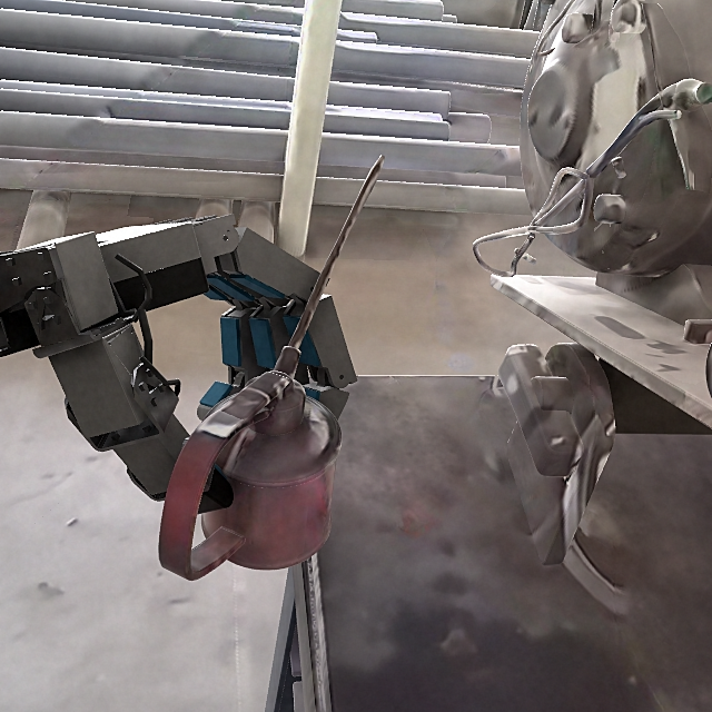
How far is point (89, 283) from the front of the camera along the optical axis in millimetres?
368

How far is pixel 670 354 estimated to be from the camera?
0.423 metres

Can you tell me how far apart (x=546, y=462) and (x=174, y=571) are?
22.5 centimetres

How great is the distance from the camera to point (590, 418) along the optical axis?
1.585 feet

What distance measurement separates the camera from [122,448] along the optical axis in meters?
0.391

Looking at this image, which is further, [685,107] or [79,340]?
[685,107]

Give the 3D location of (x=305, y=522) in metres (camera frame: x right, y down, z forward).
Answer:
(-0.028, 0.091, 0.454)

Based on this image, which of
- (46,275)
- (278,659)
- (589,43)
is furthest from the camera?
(278,659)

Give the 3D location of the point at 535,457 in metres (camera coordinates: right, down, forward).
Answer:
(0.108, 0.061, 0.499)

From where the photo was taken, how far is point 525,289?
58.0 centimetres

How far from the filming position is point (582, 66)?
18.22 inches

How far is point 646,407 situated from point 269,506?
24.0cm

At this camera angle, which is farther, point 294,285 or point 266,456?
point 294,285

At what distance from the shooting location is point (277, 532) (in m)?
0.449

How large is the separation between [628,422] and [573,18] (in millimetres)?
241

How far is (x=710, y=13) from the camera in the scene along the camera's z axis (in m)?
0.405

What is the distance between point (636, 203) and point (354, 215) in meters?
0.159

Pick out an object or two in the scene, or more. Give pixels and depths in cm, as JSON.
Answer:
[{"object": "oil can", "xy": [274, 524], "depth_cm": 44.5}]
